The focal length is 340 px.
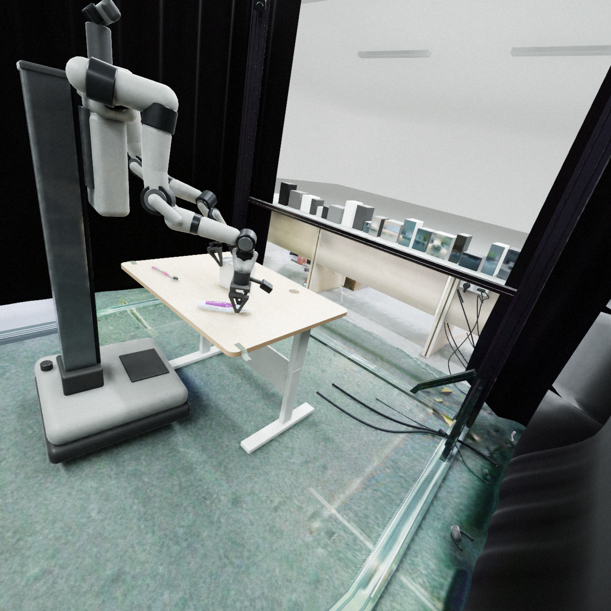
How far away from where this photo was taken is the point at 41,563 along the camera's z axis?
0.939 m

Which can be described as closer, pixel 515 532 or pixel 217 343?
pixel 217 343

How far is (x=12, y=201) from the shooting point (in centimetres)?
185.8

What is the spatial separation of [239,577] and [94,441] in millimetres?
670

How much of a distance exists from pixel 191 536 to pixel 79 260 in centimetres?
95.4

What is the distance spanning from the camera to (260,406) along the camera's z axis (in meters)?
1.648

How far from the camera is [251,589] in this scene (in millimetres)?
972

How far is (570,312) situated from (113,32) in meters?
2.760

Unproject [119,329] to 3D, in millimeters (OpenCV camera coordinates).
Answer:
(-1114, 144, 2020)

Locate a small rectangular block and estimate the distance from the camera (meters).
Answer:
[466,259], 2.157 meters

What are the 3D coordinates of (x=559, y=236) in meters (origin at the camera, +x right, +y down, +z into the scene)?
(1.007, -0.275, 1.336)

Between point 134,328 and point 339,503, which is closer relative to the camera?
point 339,503

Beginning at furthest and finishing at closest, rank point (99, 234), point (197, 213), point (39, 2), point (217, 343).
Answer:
1. point (197, 213)
2. point (99, 234)
3. point (39, 2)
4. point (217, 343)

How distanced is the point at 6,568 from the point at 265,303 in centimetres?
105.6

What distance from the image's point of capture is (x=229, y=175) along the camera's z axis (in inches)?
107.22

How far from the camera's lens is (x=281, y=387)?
1505mm

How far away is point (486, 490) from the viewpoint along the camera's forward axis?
56.47 inches

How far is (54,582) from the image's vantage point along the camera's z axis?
906 millimetres
